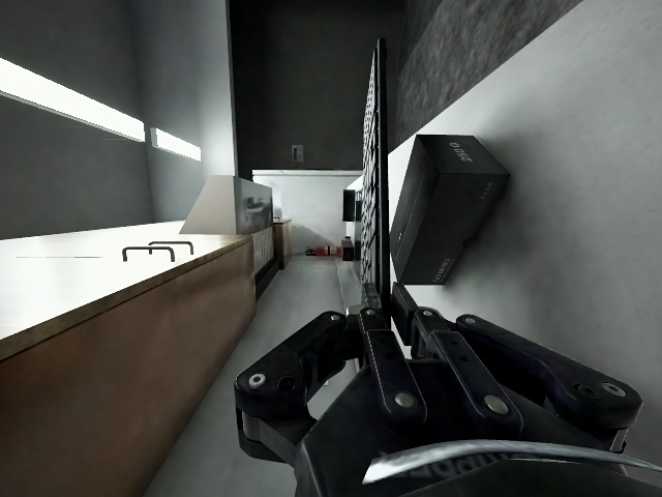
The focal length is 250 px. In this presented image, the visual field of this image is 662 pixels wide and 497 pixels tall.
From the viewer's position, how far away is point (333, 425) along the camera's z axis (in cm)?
6.9

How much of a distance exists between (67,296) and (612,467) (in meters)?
0.509

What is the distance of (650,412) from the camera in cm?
14.6

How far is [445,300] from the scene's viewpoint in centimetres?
39.8

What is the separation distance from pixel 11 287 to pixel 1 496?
0.920 ft

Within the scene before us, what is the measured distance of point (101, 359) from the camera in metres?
0.337

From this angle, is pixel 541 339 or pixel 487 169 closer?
pixel 541 339

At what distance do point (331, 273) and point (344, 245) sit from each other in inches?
8.90

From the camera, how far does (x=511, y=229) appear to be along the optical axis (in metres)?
0.257

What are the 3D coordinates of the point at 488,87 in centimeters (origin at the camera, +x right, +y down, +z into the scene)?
(18.9, -19.2, 29.4)

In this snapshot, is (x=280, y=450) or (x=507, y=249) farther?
(x=507, y=249)

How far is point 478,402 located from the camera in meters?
0.069

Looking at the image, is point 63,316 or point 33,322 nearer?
point 33,322

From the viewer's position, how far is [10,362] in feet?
0.789

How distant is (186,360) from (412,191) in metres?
0.571

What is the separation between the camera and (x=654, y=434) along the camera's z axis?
14.4 centimetres

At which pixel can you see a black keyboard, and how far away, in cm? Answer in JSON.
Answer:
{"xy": [377, 253], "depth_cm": 17.9}

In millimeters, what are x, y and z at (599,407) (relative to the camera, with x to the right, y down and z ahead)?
(80, 47, 73)
